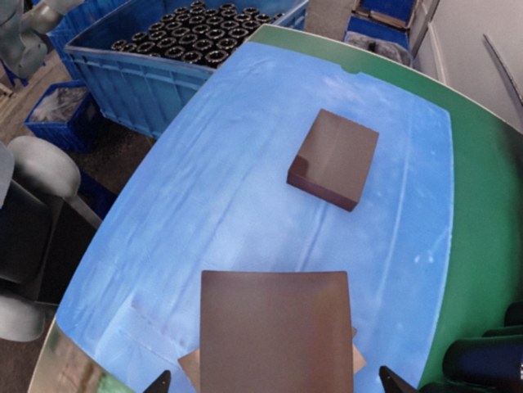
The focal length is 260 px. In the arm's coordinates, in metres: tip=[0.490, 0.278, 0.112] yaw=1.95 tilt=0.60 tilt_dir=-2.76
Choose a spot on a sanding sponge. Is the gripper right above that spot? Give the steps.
Sanding sponge: pixel (317, 173)
Where the gripper would land: (274, 359)
Offset right in the image ≈ 0.045 m
Offset up in the image ≈ 0.152 m
Image right, in the arm's axes = (cos(yaw), sin(yaw)) = (cos(1.95), sin(1.95)) = (-0.370, 0.929)
Image up, in the arm's axes = (-sin(yaw), cos(yaw)) = (-0.929, -0.370)
Move = offset right × image right + offset up × image up = 0.045 × (-0.370, 0.929) + 0.152 × (-0.929, -0.370) = (-0.158, -0.014) m
New position = tip + move = (0.490, 0.278) + (-0.158, -0.014) = (0.332, 0.264) m
Length of the move = √((-0.158)² + (-0.014)²) = 0.159 m
Lined up (within 0.02 m)? 0.159 ≥ 0.02, so no
